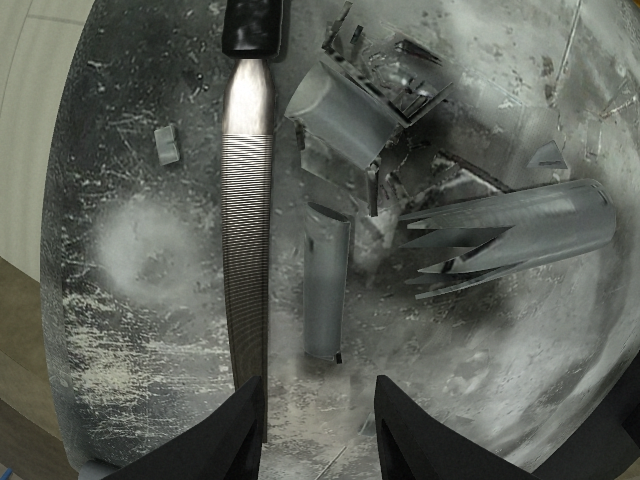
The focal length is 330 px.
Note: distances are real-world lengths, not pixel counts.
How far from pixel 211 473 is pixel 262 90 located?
137mm

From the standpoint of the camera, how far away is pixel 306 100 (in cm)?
10.3

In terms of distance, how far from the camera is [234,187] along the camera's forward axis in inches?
5.79

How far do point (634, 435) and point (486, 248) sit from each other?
1.905 feet

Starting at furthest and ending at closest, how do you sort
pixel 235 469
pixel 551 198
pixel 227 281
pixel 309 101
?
pixel 227 281 > pixel 551 198 > pixel 309 101 > pixel 235 469

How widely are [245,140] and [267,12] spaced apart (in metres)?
0.057

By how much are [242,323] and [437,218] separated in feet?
0.368

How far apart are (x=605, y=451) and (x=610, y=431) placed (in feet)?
0.285

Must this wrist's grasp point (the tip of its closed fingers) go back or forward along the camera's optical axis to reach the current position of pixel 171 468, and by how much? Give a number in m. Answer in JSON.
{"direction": "back", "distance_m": 0.057}

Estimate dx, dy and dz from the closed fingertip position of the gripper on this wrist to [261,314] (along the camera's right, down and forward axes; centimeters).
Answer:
(-3.0, -1.1, 6.6)

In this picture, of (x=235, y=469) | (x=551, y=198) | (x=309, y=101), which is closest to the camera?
(x=235, y=469)

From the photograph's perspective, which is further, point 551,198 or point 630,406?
point 630,406

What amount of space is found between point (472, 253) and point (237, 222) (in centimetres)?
10.4

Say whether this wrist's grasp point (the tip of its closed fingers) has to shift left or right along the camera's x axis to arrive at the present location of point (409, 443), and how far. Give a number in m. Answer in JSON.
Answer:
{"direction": "right", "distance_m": 0.020}

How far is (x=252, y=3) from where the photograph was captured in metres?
0.110

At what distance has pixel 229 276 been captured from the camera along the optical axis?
0.162m

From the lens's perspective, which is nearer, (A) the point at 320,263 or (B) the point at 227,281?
(A) the point at 320,263

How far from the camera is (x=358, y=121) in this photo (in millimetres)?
105

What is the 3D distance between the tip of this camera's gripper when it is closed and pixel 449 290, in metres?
0.068

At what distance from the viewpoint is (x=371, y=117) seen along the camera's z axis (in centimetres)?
10.6

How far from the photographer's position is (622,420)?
33.3 cm

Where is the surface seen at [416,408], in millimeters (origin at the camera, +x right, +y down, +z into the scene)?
(24, 42, 74)

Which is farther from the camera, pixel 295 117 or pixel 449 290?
pixel 449 290

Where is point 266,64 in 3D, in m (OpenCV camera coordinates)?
(-0.023, -0.076, 0.129)

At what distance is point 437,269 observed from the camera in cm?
12.3

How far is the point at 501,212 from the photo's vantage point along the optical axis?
0.125m

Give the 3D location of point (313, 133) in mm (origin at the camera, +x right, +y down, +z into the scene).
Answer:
(-2, -38, 113)
